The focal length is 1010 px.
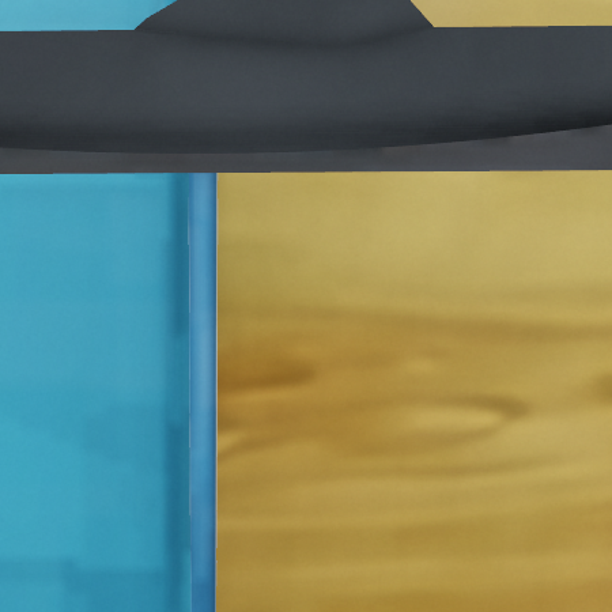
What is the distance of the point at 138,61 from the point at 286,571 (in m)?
0.25

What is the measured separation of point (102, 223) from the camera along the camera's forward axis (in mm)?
94

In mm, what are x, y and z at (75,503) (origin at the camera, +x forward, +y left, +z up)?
(102, 24, -21)

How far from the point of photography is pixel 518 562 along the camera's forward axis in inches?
10.50

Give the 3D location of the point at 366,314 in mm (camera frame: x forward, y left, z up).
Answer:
(250, -14, -2)

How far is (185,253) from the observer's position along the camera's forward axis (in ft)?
0.30

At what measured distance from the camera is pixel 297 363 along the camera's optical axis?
0.25 m

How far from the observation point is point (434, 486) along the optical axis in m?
0.26

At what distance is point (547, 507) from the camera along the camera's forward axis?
26.5 cm

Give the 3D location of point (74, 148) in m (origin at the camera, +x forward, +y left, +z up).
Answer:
(0.020, 0.005, 0.003)

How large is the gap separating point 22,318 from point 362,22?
0.274 ft

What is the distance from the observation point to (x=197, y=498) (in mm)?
85

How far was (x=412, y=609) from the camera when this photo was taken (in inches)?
10.42

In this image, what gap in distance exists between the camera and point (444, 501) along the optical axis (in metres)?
0.26
